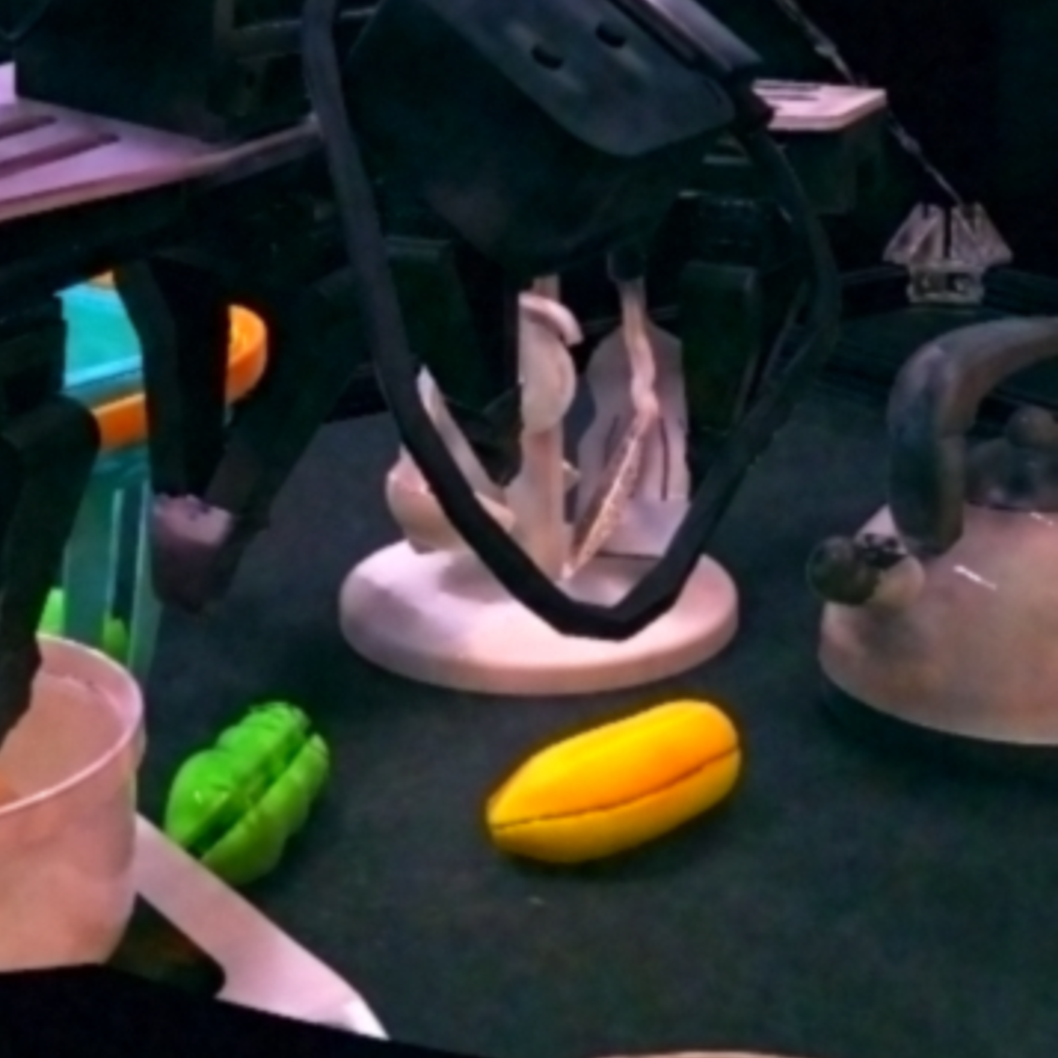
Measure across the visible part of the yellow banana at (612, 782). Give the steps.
Physical size ≈ 3.3 cm
Edge pixels: (594, 729), (635, 844)
Size in pixels = √((635 − 594)² + (844 − 729)²) = 122 px
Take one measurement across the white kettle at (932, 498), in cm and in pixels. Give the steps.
Physical size ≈ 12.5 cm
Edge pixels: (932, 340), (932, 764)
Size in pixels = 764 − 340 = 424 px
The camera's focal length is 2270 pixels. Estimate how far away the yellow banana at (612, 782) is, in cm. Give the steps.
Depth = focal length × physical size ÷ size in pixels = 2270 × 3.3 ÷ 122 = 61.4 cm
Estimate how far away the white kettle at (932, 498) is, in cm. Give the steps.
Depth = focal length × physical size ÷ size in pixels = 2270 × 12.5 ÷ 424 = 66.9 cm
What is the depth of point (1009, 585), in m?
0.663
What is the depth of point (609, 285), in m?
1.145
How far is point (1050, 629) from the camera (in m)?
0.655
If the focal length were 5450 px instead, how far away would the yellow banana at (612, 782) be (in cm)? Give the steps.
Depth = focal length × physical size ÷ size in pixels = 5450 × 3.3 ÷ 122 = 147.4 cm
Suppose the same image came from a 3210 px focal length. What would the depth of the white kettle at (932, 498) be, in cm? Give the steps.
Depth = focal length × physical size ÷ size in pixels = 3210 × 12.5 ÷ 424 = 94.6 cm
